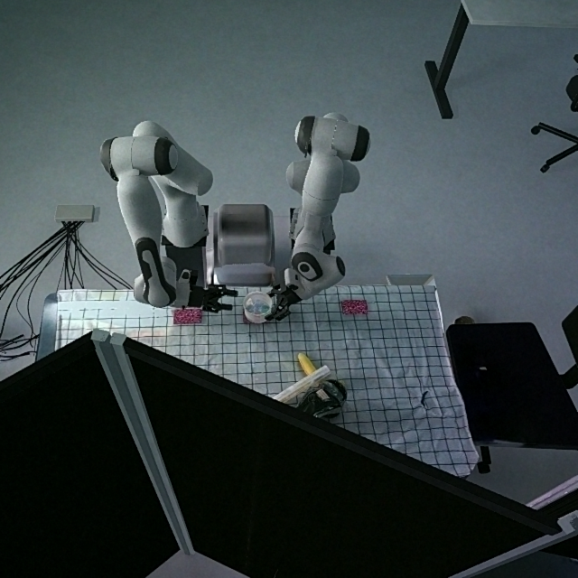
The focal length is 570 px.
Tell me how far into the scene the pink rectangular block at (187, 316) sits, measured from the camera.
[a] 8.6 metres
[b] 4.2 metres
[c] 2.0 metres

c

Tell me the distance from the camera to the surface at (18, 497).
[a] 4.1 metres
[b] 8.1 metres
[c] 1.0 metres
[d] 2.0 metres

c

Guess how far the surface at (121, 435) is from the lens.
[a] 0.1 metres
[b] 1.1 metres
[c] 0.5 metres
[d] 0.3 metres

b

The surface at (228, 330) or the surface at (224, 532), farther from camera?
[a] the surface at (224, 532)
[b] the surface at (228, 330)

b

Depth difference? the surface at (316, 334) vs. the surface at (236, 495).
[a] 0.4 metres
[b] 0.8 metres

b

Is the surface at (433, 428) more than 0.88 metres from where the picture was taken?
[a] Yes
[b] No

a

